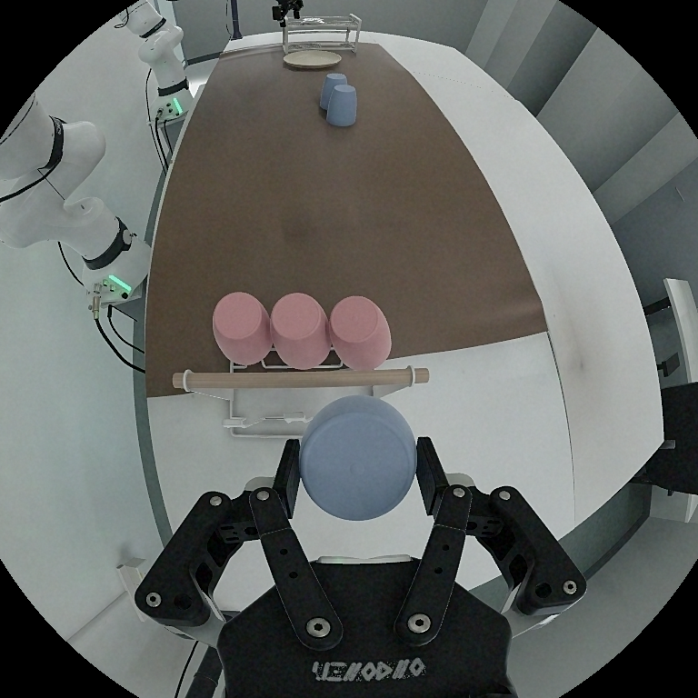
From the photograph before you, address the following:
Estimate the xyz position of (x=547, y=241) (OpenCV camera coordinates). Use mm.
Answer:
(518, -281, 567)

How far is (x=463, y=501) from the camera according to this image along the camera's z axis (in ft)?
0.295

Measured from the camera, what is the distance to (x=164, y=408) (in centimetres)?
38.8

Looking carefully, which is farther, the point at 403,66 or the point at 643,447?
the point at 403,66

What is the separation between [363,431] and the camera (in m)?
0.122

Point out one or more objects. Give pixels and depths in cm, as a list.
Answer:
- white dish rack (304, 46): 69.0 cm
- blue cup (345, 465): 11.9 cm
- beige plate (321, 59): 69.0 cm
- pink cup (371, 332): 28.5 cm
- white cup rack (206, 384): 23.5 cm

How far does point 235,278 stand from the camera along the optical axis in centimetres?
45.0

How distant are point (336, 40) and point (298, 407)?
5.573 ft

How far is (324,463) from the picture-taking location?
0.120 meters

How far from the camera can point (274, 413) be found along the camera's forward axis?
0.411m

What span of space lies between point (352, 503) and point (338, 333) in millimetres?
196

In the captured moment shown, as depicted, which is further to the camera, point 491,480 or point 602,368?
point 602,368

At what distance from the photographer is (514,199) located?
1.916 feet

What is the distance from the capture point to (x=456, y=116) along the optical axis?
0.655m

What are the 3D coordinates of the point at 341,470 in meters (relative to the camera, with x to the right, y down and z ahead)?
(-0.004, 0.055, 0.119)

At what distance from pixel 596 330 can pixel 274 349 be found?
77.1cm

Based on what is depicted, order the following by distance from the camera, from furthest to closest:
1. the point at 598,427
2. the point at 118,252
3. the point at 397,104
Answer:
the point at 397,104
the point at 598,427
the point at 118,252

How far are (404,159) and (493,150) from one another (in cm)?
34.8
